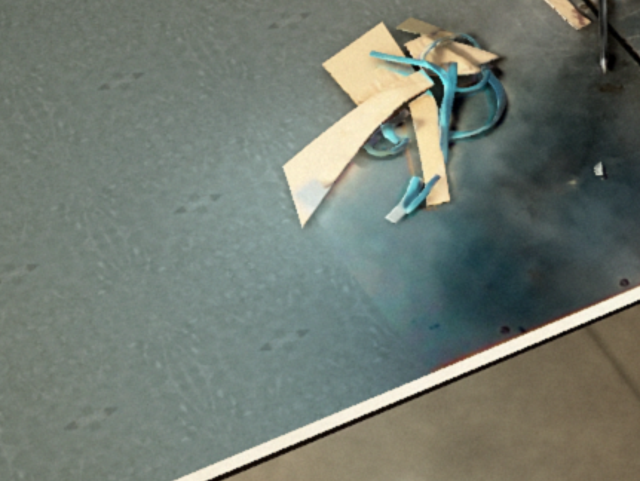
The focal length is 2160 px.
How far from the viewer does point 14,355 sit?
1852 millimetres

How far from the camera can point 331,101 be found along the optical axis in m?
2.044

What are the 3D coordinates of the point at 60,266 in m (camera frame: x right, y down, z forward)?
(-0.230, 0.023, 1.917)

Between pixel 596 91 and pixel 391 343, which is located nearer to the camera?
pixel 391 343

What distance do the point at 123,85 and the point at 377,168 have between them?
0.267 meters

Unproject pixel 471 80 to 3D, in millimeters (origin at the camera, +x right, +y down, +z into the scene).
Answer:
(144, -152, 2057)

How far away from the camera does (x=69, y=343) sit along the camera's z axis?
6.099ft

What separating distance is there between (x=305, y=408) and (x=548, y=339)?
0.811 ft

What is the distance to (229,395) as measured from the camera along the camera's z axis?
181.7cm

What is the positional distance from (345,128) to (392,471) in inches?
35.07

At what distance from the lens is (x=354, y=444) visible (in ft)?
9.258

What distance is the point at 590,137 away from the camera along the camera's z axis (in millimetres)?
2004

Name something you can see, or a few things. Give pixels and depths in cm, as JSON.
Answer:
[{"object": "dark pointed pen", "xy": [602, 17], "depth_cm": 209.9}]

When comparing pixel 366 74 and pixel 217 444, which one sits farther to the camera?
pixel 366 74

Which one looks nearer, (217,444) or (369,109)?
(217,444)

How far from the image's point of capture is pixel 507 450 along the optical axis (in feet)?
9.213

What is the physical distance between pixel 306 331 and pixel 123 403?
0.557 ft

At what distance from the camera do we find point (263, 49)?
209.3 centimetres
